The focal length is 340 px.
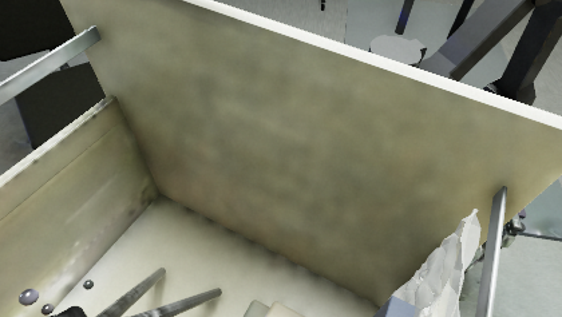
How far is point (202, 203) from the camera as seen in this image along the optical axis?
418 mm

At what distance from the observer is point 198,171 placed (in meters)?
0.360

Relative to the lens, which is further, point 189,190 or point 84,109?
point 84,109

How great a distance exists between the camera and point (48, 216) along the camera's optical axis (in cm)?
31.8

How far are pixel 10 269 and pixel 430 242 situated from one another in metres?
0.351

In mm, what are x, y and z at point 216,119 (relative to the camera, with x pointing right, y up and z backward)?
(-52, 31, -277)

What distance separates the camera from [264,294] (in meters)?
0.384

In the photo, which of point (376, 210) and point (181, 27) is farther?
point (376, 210)

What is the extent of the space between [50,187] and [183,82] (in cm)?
15.9

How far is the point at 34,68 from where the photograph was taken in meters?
0.239

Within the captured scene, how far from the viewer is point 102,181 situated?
0.359 metres

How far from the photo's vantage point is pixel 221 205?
15.47 inches

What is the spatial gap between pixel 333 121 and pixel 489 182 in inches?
3.79

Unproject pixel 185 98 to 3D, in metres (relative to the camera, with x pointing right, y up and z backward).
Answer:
(-0.076, 0.048, -0.276)

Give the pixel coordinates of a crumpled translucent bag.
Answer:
(436, 285)

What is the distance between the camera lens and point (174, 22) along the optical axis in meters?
0.221

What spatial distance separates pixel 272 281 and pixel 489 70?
1165 millimetres

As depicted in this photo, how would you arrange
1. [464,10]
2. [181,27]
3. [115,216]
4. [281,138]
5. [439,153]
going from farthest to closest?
[464,10], [115,216], [281,138], [181,27], [439,153]
